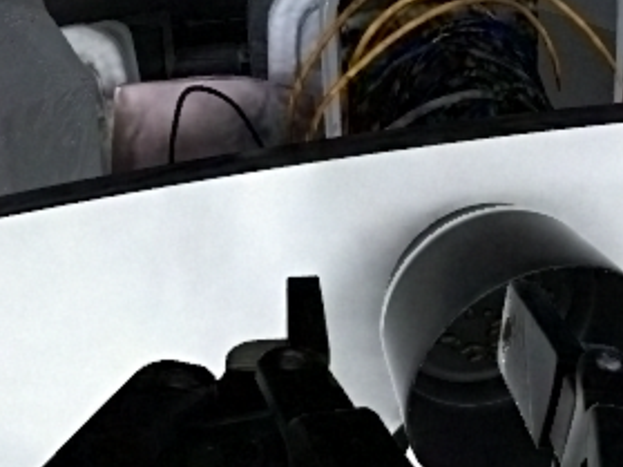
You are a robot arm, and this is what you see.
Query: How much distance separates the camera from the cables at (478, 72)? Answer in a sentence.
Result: The z-distance from the camera to the cables at (478, 72) is 23.8 in.
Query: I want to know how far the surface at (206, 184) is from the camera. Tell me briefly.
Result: The surface at (206, 184) sits 13.5 in from the camera.
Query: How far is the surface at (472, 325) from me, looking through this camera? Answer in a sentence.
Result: As far as I can tell, the surface at (472, 325) is 15.2 in from the camera.
